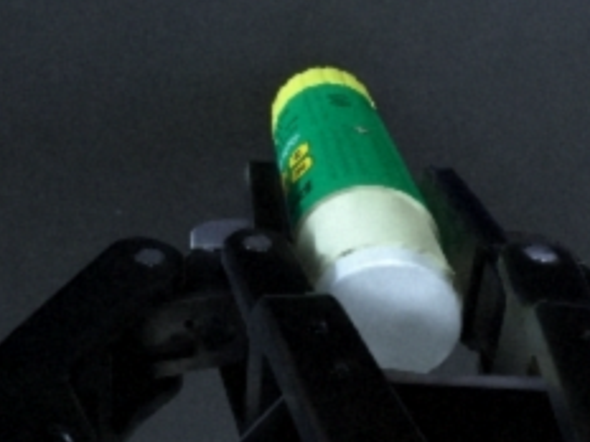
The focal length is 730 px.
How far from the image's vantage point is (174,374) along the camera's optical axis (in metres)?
0.12

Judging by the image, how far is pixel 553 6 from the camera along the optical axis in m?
0.24

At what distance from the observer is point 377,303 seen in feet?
0.42

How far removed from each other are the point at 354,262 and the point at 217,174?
0.13 m

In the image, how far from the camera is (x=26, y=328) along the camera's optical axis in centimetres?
9.9

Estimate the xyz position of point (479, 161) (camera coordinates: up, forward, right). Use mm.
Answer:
(21, 263, 60)

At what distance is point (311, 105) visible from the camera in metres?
0.19

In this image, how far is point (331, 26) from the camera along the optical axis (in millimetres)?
233

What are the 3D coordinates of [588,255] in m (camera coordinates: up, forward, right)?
(-0.011, 0.286, 0.101)

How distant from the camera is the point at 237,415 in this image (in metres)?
0.12

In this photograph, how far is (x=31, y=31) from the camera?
220 mm

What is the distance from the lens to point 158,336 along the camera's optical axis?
0.12 m

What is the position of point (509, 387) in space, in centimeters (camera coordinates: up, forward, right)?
(-2.1, 10.6, 2.7)
